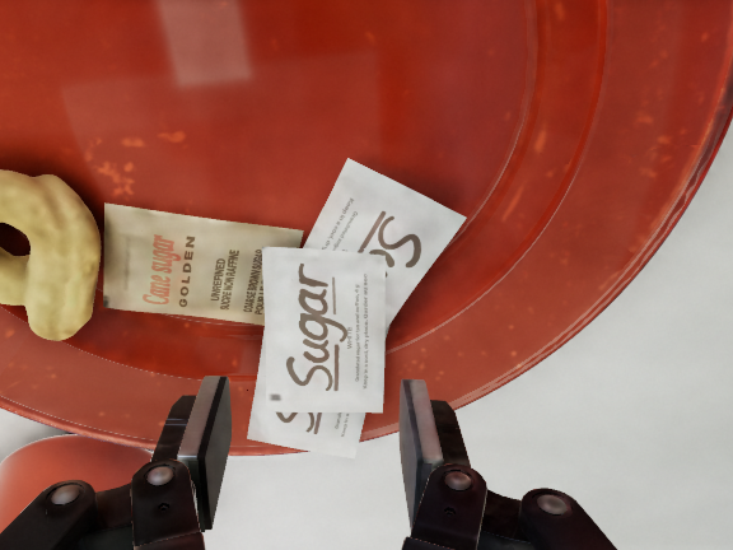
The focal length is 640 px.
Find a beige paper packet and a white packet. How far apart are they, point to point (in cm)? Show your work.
Beige paper packet: at (228, 275), depth ≈ 21.1 cm
White packet: at (345, 354), depth ≈ 21.6 cm
Difference across the image ≈ 4.7 cm
Depth difference = 21.6 - 21.1 = 0.5 cm
Total distance = √(difference across the image² + depth difference²) = √(4.7² + 0.5²) = 4.7 cm
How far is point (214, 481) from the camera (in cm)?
15.5
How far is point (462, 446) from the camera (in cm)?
15.2
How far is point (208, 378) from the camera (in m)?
0.172
